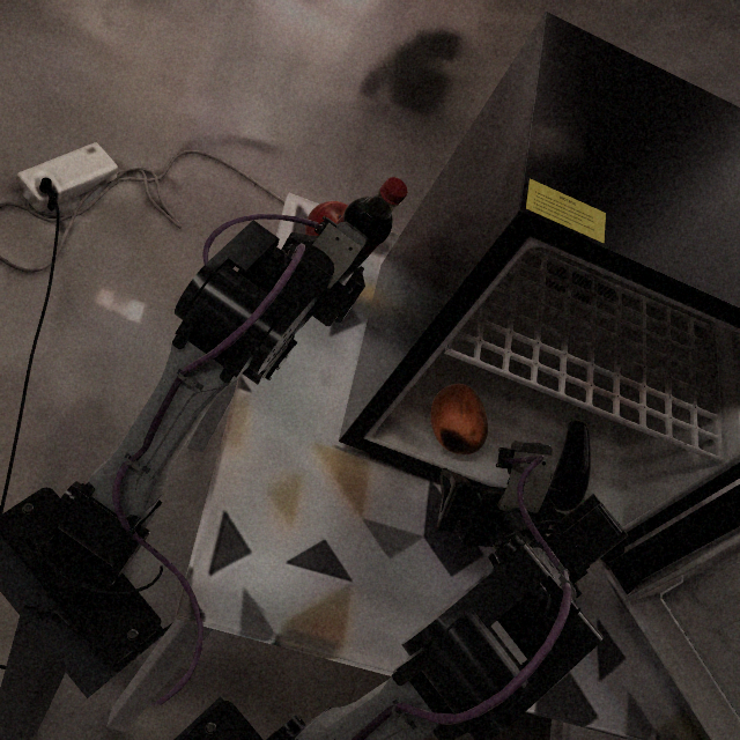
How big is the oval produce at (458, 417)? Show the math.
Physical size ≈ 9.2 cm
Opposite edges: (452, 385), (466, 455)
Size in pixels = sqrt((466 - 452)^2 + (455 - 385)^2) = 71 px
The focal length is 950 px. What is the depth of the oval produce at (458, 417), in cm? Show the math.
Depth = focal length * physical size / size in pixels = 950 * 9.2 / 71 = 123.1 cm
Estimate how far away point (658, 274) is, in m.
0.881
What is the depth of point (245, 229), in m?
0.864
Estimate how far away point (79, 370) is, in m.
2.017
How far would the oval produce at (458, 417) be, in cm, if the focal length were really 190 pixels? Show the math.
Depth = focal length * physical size / size in pixels = 190 * 9.2 / 71 = 24.6 cm
